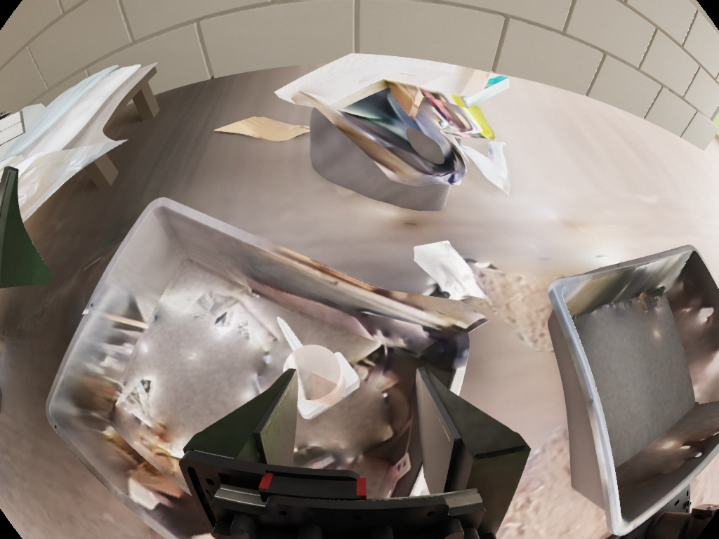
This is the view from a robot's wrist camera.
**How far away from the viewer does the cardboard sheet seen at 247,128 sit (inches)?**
20.3

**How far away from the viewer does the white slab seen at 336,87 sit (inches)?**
11.2

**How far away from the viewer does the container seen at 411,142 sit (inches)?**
12.9

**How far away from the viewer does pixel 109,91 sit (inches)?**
14.5

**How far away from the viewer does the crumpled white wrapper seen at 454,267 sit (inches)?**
13.0

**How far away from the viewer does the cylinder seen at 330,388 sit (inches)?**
7.2

